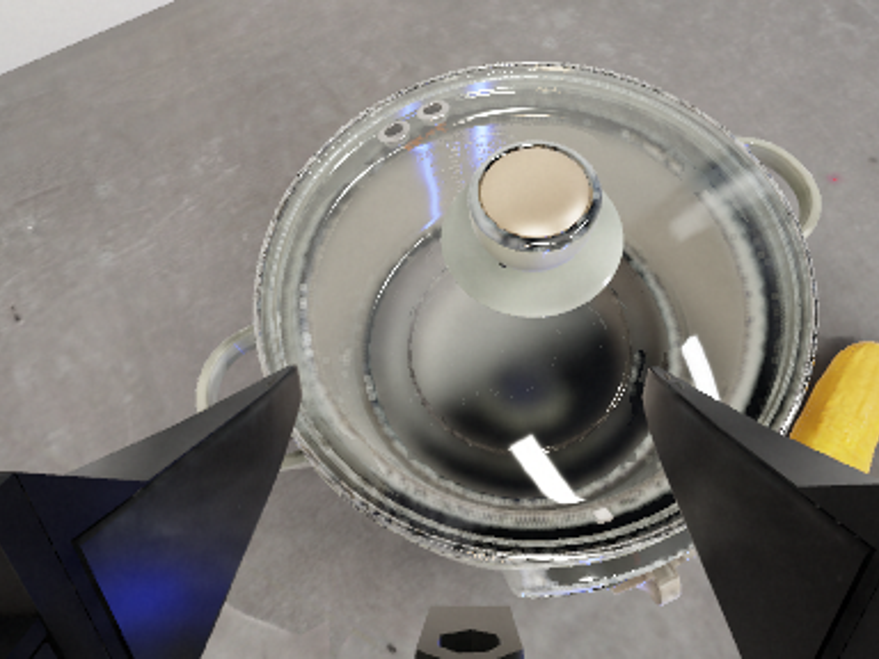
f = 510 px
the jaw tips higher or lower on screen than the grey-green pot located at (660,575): higher
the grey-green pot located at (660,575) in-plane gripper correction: 75 mm right / 103 mm down
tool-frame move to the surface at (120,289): 270 mm left / 71 mm down / 248 mm forward
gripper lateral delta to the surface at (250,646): 127 mm left
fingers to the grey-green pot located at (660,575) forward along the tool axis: 24 mm
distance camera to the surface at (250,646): 294 mm
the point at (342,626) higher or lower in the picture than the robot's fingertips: lower
